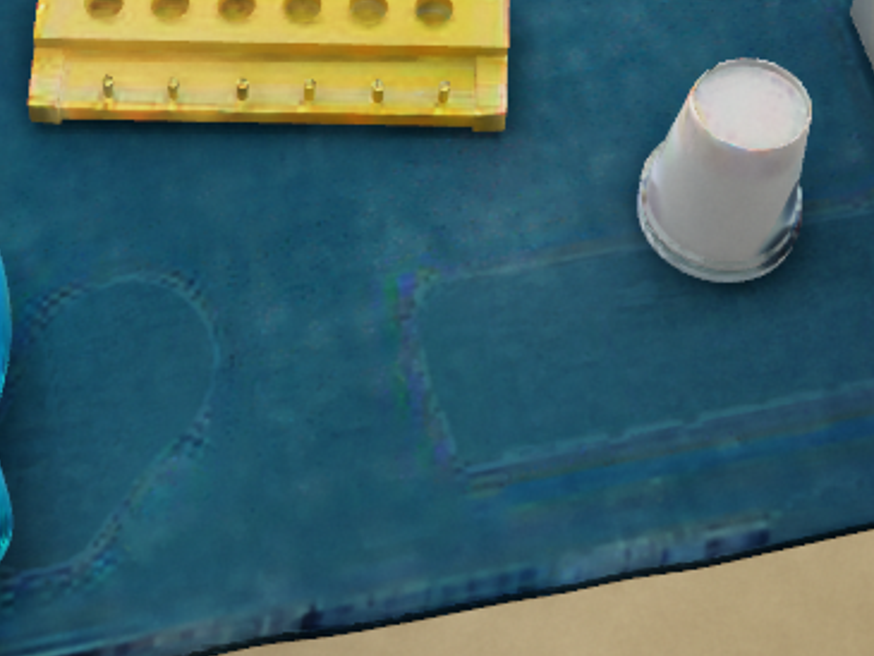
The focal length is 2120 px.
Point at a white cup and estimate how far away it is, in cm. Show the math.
Pixel: (731, 154)
Edges: (713, 267), (735, 59)
Apparent size = sqrt((735 - 713)**2 + (267 - 59)**2) = 209 px
True size ~ 9.6 cm
Depth = focal length * true size / apparent size = 2120 * 9.6 / 209 = 97.4 cm
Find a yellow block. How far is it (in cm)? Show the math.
Pixel: (384, 58)
Edges: (36, 46), (507, 54)
Apparent size = sqrt((507 - 36)**2 + (54 - 46)**2) = 471 px
True size ~ 22.3 cm
Depth = focal length * true size / apparent size = 2120 * 22.3 / 471 = 100.4 cm
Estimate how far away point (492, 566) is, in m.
0.886
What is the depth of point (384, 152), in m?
0.994
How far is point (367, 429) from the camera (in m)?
0.920
